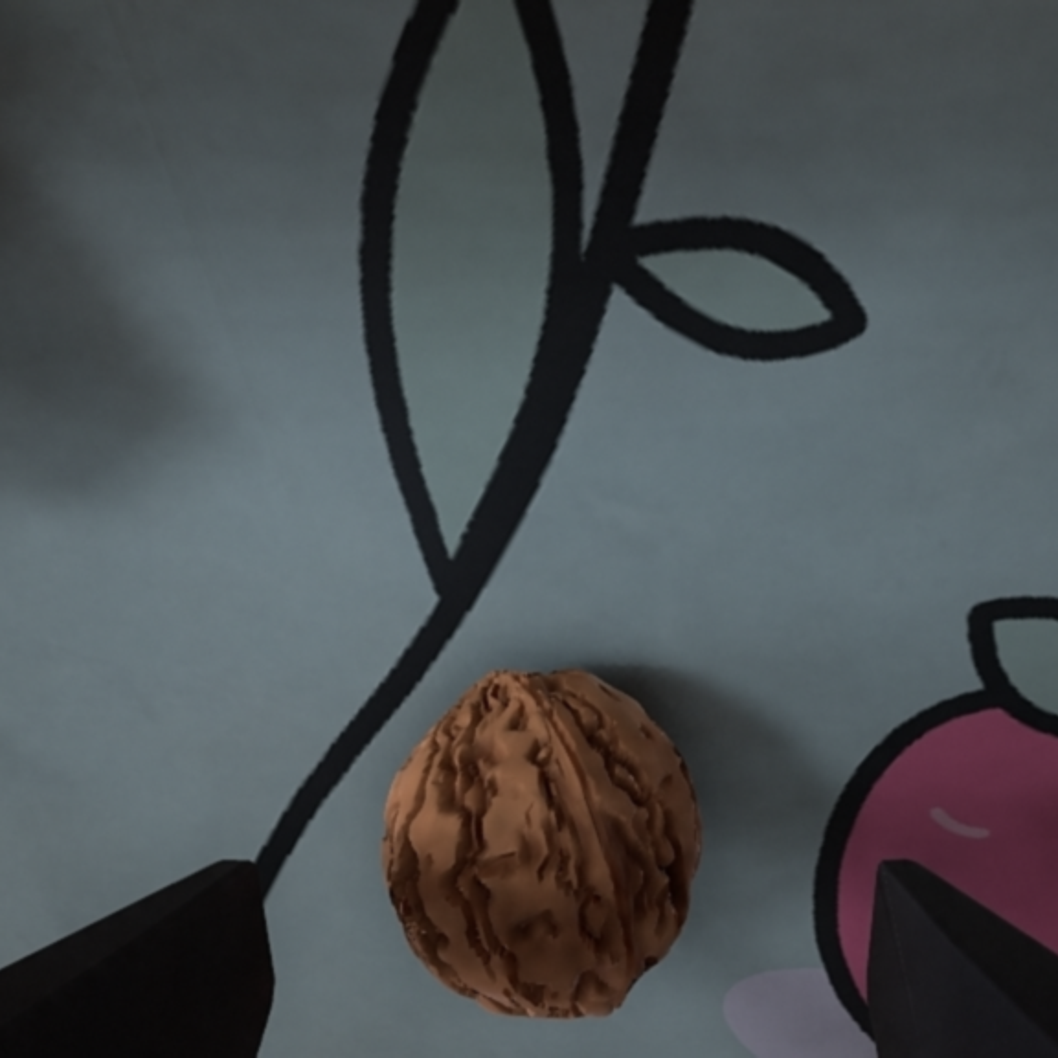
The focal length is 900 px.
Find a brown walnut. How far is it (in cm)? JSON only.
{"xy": [500, 832], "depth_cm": 7.3}
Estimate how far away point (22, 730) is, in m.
0.099
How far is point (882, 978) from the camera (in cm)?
7.2
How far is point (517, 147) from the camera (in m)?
0.072
